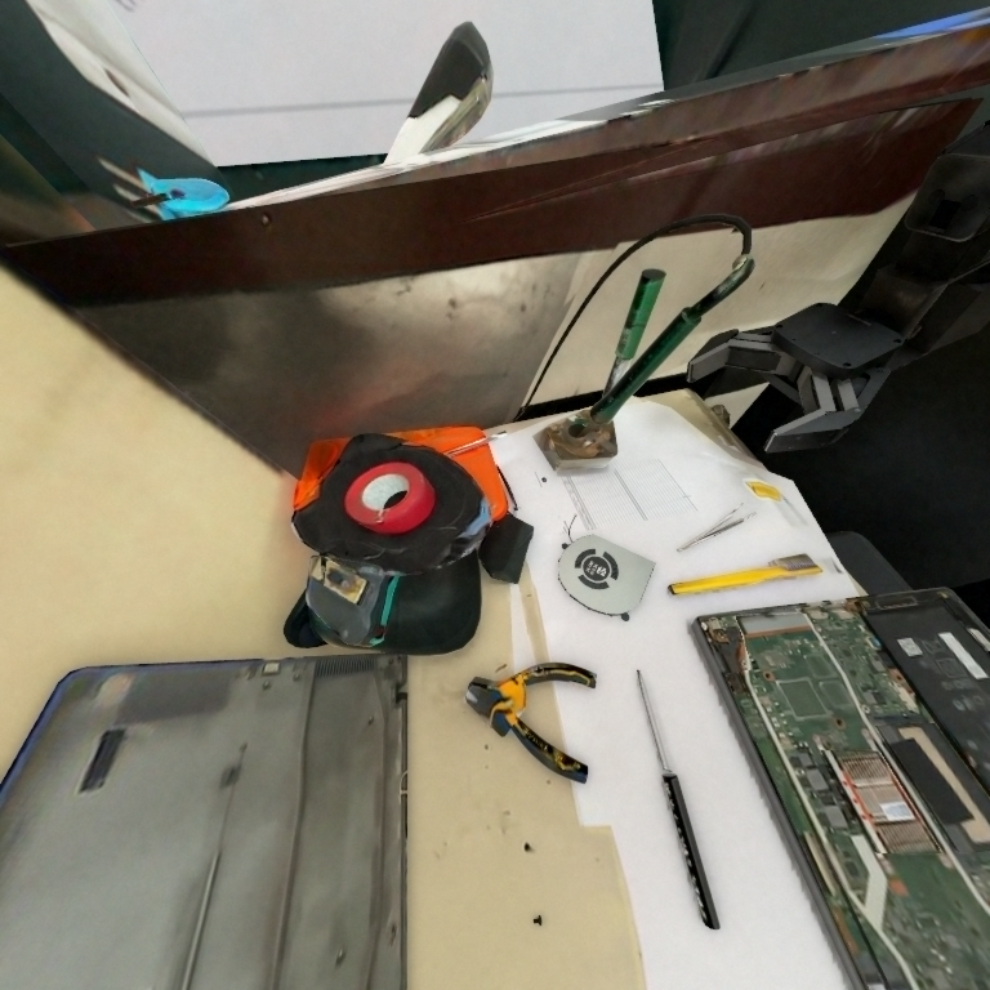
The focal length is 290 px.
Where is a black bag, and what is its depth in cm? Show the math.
Position in the image: (417, 628)
Opposite edges: (293, 607), (482, 601)
Size in the image = √((482 - 293)² + (607 - 601)²) = 189 px
Physical size ≈ 16.9 cm
Depth = focal length · physical size / size in the image = 290 · 16.9 / 189 = 25.9 cm
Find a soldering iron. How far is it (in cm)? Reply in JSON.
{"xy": [669, 335], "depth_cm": 22.1}
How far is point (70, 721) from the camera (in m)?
0.129
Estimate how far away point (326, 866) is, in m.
0.184
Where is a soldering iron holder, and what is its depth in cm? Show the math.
Position in the image: (592, 445)
Opposite edges: (545, 458), (614, 429)
Size in the image = √((614 - 545)² + (458 - 429)²) = 75 px
Physical size ≈ 9.8 cm
Depth = focal length · physical size / size in the image = 290 · 9.8 / 75 = 37.9 cm
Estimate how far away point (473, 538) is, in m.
0.244
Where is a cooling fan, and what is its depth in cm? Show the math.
Position in the image: (585, 572)
Opposite edges: (579, 603), (616, 544)
Size in the image = √((616 - 579)² + (603 - 544)²) = 70 px
Physical size ≈ 8.0 cm
Depth = focal length · physical size / size in the image = 290 · 8.0 / 70 = 33.1 cm
